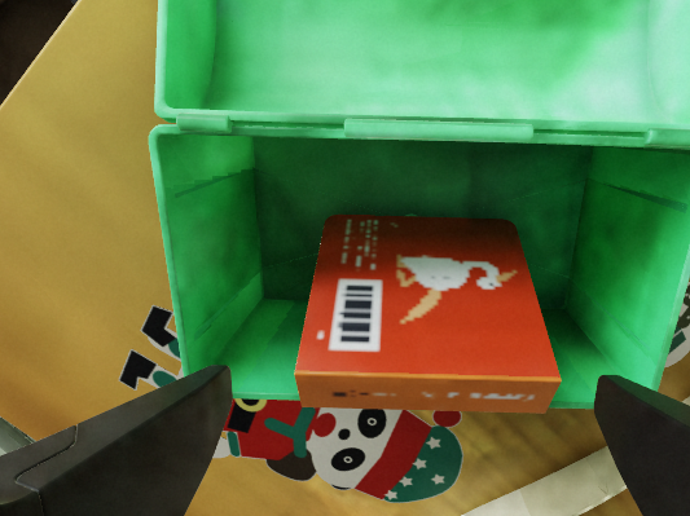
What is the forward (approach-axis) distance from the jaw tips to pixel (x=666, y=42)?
~0.040 m.
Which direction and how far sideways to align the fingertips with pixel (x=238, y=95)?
Left by 0.049 m.
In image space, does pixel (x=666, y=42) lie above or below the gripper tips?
Above.
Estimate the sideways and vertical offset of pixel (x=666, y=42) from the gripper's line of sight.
Right by 0.070 m, up by 0.084 m.
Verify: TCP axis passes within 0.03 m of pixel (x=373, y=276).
Yes.
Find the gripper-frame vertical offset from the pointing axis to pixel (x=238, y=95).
Up by 0.070 m.
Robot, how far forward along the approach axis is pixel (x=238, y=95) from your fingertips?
~0.040 m.
